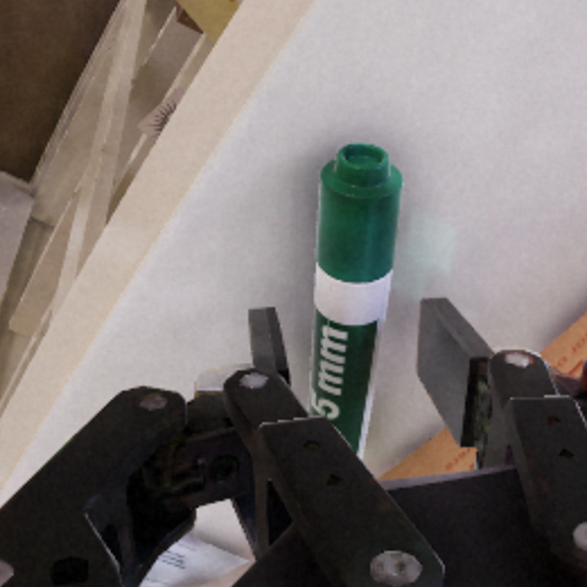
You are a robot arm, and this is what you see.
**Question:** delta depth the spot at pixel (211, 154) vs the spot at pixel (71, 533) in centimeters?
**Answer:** 6.7

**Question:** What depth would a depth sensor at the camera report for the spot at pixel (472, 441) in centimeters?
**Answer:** 14.1

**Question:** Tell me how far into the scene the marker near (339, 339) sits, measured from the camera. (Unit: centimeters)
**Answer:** 16.6

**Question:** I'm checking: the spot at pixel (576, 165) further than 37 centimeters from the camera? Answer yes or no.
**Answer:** no

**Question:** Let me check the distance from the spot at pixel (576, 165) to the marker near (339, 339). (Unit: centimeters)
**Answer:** 7.4

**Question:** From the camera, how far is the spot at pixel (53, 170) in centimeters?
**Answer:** 122.9

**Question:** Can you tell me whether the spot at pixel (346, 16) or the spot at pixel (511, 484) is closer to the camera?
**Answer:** spot at pixel (511, 484)

